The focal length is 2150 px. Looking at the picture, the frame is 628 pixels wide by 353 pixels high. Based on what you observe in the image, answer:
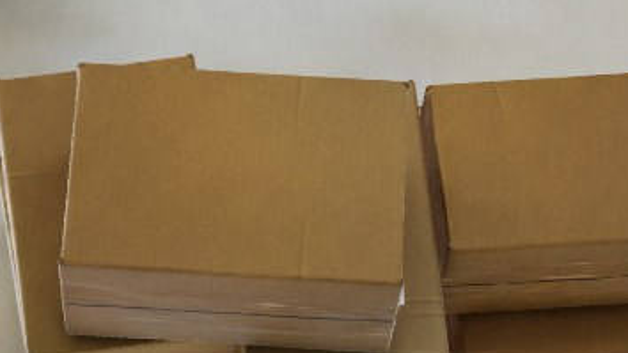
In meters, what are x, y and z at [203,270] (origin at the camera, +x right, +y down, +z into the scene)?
(-0.062, 0.052, 1.194)

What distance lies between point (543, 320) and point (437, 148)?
14.5 cm

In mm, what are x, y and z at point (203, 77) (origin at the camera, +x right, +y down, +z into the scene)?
(-65, -58, 1249)

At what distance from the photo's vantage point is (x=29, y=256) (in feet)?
4.277

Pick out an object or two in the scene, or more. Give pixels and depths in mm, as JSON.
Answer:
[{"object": "brown cardboard parcel", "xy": [302, 211], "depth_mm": 1213}]

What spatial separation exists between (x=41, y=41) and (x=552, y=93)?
0.424 meters

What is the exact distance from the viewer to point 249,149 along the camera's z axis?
1.228m

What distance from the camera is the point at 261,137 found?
1232 millimetres

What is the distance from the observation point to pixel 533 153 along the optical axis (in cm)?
135.2

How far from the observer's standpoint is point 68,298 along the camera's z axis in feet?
4.038

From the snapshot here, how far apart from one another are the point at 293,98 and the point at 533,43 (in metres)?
0.419

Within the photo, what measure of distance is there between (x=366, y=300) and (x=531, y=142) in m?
0.197

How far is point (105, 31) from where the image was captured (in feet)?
5.270

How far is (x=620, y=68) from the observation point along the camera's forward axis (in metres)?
1.616

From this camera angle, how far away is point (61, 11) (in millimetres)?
1612
